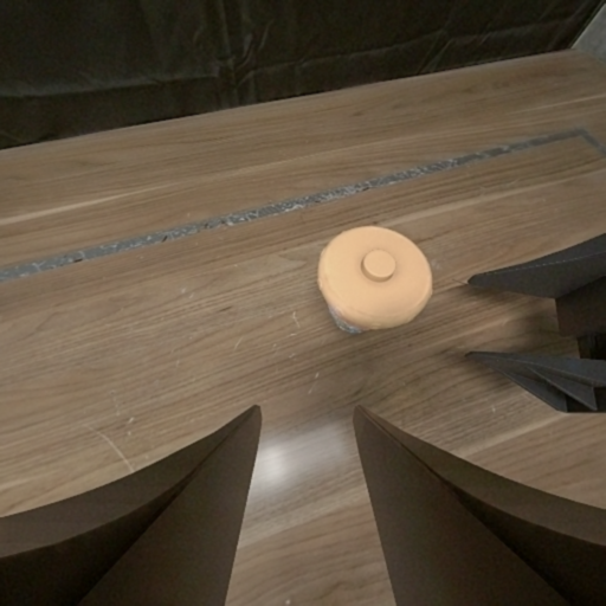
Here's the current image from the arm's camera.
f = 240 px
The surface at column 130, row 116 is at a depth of 0.420 meters.
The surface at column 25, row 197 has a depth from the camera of 0.362 meters.
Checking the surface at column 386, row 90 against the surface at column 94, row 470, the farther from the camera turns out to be the surface at column 386, row 90.
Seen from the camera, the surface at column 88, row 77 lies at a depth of 0.363 meters.
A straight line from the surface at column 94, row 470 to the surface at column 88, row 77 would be 0.535 meters long.
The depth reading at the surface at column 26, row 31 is 0.308 meters.
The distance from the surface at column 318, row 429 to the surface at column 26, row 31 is 0.609 meters.
